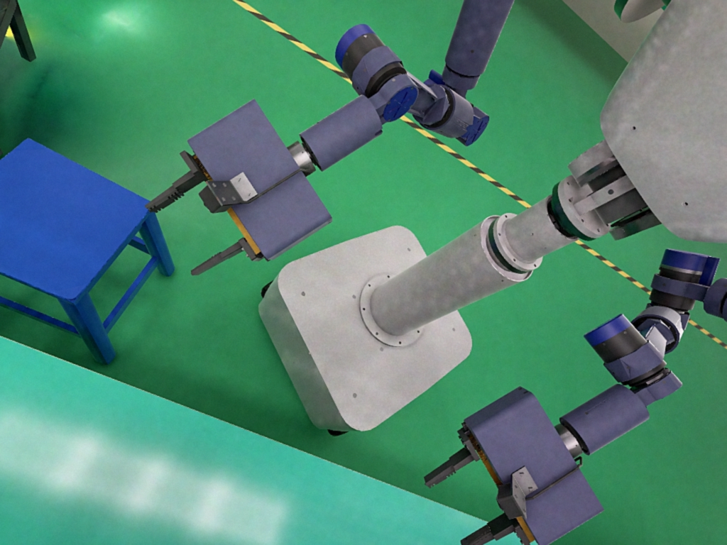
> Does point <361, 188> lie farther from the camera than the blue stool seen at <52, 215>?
yes
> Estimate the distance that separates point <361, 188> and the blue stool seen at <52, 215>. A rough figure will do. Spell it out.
one hundred twenty-five centimetres
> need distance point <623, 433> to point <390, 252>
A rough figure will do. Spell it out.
ninety-four centimetres
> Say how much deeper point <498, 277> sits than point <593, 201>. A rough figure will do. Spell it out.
seventeen centimetres
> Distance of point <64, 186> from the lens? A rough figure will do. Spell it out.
seventy-eight centimetres
